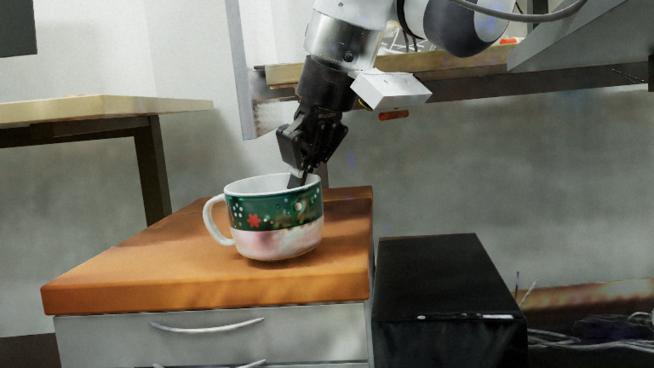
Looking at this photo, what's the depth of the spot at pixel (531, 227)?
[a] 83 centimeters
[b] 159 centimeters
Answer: [b] 159 centimeters
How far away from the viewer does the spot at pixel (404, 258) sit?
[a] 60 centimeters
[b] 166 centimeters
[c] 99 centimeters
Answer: [c] 99 centimeters
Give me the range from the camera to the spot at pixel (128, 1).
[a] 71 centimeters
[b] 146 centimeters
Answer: [b] 146 centimeters
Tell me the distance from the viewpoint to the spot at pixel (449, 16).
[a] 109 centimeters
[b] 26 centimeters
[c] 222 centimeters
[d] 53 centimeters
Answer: [d] 53 centimeters
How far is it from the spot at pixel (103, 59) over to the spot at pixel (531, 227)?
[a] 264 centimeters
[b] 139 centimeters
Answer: [b] 139 centimeters
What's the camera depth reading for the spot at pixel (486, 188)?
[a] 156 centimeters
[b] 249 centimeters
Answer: [a] 156 centimeters
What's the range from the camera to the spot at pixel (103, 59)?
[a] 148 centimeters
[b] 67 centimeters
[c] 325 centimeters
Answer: [a] 148 centimeters
